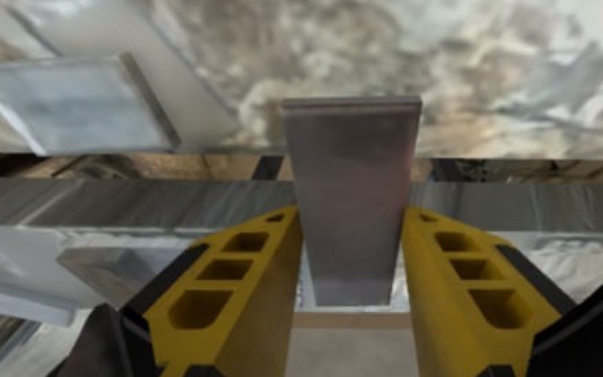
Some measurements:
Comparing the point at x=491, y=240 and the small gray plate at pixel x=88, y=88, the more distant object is the small gray plate at pixel x=88, y=88.
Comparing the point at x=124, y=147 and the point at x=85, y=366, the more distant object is the point at x=124, y=147.
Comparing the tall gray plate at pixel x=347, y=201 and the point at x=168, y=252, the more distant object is the point at x=168, y=252.
